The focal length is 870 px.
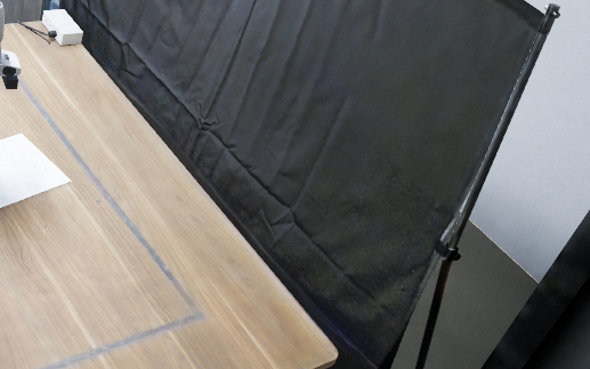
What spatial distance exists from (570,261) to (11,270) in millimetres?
1427

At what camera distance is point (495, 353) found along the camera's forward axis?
8.513 feet

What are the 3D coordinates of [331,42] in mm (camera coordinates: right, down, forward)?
(85, -336, 2074)

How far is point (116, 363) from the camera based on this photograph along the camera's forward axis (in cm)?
177.4

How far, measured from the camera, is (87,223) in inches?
81.35

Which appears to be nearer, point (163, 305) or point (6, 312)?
point (6, 312)

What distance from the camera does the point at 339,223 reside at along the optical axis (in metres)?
2.10

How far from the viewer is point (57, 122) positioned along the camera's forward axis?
2332 mm

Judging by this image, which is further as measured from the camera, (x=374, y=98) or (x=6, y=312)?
(x=374, y=98)

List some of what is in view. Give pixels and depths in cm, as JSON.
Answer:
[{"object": "white power socket box", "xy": [58, 29], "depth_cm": 261.2}, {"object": "white paper", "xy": [2, 170], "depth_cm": 211.4}]

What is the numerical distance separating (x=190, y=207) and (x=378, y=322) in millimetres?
560

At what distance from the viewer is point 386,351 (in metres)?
2.10

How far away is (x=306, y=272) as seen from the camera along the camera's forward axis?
2.19 meters

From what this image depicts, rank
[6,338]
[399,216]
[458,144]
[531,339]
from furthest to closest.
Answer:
1. [531,339]
2. [399,216]
3. [458,144]
4. [6,338]

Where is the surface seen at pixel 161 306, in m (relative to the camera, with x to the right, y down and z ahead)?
(-0.301, 0.275, 1.934)

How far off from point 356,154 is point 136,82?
34.44 inches

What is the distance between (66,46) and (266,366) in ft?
4.21

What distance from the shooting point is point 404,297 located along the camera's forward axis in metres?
2.02
